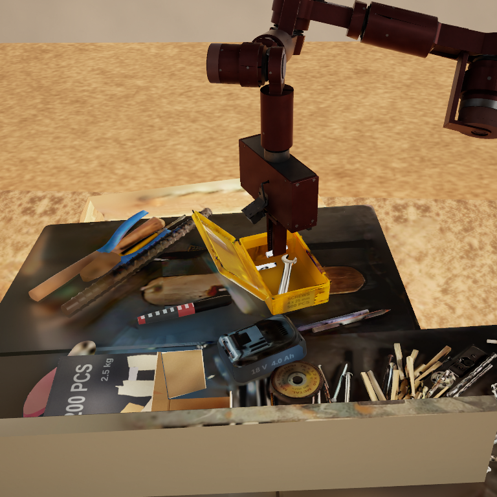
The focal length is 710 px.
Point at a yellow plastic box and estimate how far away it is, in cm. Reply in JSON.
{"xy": [239, 263], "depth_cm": 117.0}
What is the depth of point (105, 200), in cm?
237.2
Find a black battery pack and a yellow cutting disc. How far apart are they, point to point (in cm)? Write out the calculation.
Black battery pack: at (250, 342), depth ~ 103.0 cm
Yellow cutting disc: at (285, 375), depth ~ 101.8 cm
Difference in the image plane ~ 6.9 cm
Depth difference = 103.0 - 101.8 = 1.2 cm
Distance = sqrt(difference in the image plane**2 + depth difference**2) = sqrt(6.9**2 + 1.2**2) = 7.0 cm
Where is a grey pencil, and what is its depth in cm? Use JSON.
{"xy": [337, 319], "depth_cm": 111.4}
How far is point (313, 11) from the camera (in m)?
1.254
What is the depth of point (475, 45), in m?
1.248
